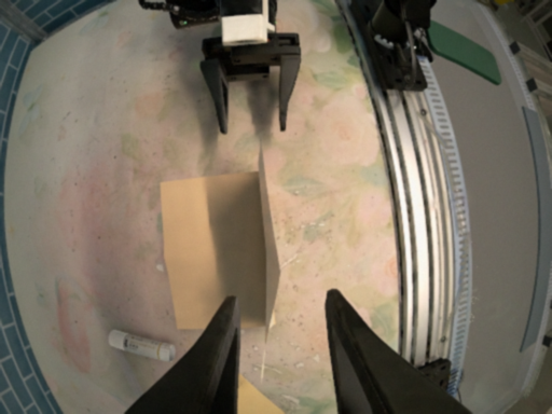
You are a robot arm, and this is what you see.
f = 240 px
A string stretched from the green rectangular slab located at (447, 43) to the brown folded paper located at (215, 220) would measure 50 centimeters.
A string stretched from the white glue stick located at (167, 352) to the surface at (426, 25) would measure 53 centimeters.
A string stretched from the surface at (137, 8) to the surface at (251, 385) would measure 66 centimeters.
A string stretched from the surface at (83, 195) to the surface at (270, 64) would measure 31 centimeters.
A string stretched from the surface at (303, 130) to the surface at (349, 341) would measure 26 centimeters.
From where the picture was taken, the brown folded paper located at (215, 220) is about 28 centimeters away.
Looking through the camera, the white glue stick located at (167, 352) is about 25 centimeters away.
